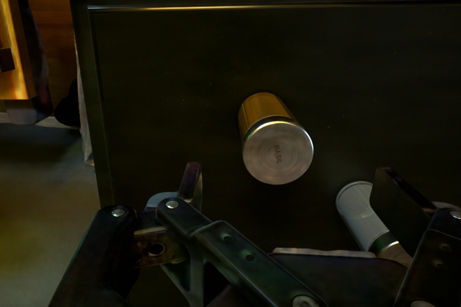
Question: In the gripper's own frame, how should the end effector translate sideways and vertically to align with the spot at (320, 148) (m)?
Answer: right: 0.060 m, down: 0.038 m

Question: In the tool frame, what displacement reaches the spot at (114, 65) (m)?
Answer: left: 0.128 m, up: 0.037 m, forward: 0.124 m

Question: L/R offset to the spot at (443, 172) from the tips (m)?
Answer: right: 0.176 m

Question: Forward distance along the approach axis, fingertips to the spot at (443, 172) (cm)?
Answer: roughly 12.4 cm

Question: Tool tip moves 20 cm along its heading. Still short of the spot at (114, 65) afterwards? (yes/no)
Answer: no

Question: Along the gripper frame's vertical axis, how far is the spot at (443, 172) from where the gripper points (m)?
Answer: down: 0.060 m

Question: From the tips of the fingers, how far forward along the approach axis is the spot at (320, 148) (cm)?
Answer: roughly 12.4 cm

